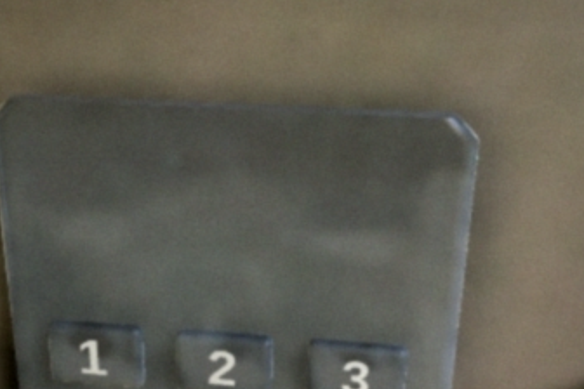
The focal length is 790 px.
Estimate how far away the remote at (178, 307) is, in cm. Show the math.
Physical size ≈ 4.3 cm
Edge pixels: (10, 307), (460, 307)
Apparent size = 460 - 10 = 450 px
Depth = focal length · physical size / apparent size = 790 · 4.3 / 450 = 7.5 cm
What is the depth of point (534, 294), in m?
0.076
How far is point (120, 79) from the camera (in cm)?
6.9
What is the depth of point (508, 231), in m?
0.073
